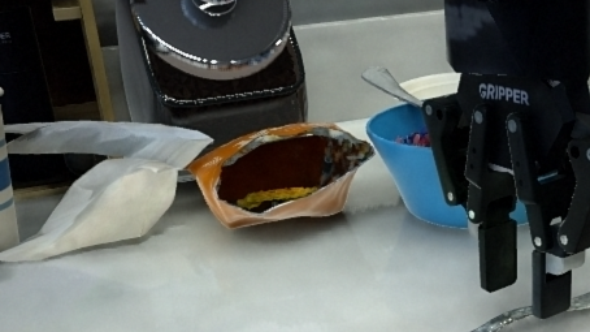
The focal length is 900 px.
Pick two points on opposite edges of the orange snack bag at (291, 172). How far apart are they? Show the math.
Real span ≈ 12.1 cm
Edge pixels: (199, 185), (364, 162)
Span in the image = √((364 - 199)² + (185 - 162)²) = 167 px
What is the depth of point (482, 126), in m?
0.44
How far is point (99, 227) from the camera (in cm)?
65.0
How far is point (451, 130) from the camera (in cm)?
48.0
